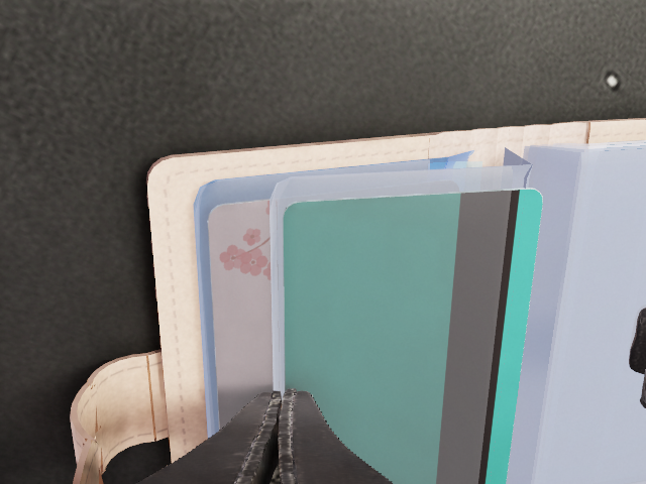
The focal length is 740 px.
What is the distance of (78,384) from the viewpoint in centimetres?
14.9

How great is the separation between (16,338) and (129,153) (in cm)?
4.2

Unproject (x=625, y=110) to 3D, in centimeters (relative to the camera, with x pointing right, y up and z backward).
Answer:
(7.0, 3.1, -17.1)

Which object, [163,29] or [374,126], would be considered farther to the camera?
[374,126]

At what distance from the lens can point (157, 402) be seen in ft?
0.509

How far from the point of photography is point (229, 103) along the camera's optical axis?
5.46 inches

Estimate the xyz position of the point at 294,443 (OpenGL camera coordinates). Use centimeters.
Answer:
(-0.5, -3.3, -12.1)

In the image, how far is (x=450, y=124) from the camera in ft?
0.514

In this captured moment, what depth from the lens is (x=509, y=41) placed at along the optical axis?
6.07 inches

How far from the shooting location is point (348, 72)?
5.69 inches

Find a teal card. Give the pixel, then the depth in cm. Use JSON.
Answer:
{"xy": [500, 431], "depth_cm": 17.3}

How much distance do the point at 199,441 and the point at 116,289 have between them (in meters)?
0.040

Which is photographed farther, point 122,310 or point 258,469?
point 122,310

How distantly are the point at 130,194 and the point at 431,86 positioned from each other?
6.4 cm

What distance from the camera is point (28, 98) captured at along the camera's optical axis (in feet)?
0.415

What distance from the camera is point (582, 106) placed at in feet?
0.547
